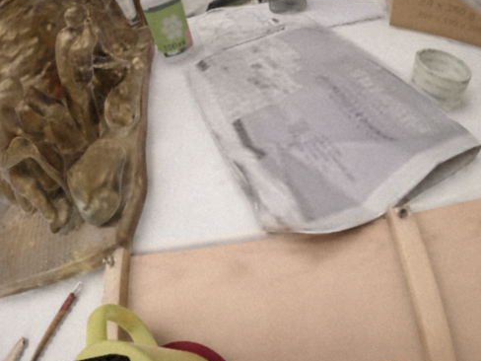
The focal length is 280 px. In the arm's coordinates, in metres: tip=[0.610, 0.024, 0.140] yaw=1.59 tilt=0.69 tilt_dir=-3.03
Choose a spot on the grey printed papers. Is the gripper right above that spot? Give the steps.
Grey printed papers: pixel (325, 105)
Going straight down, the gripper lands at: (277, 351)
Gap right in the image ≈ 0.056 m
Gap up in the image ≈ 0.268 m
Image right, in the arm's axes = (cos(yaw), sin(yaw)) = (cos(1.59), sin(1.59)) = (-0.019, 1.000)
Image up, in the arm's axes = (-sin(yaw), cos(yaw)) = (-1.000, -0.019)
Move = gap right × image right + gap up × image up = 0.056 × (-0.019, 1.000) + 0.268 × (-1.000, -0.019) = (-0.269, 0.051) m
Target = tip + move = (0.610, 0.024) + (-0.269, 0.051) = (0.341, 0.075) m
Length of the move = √((-0.269)² + 0.051²) = 0.274 m
Lined up (within 0.02 m)? 0.274 ≥ 0.02, so no
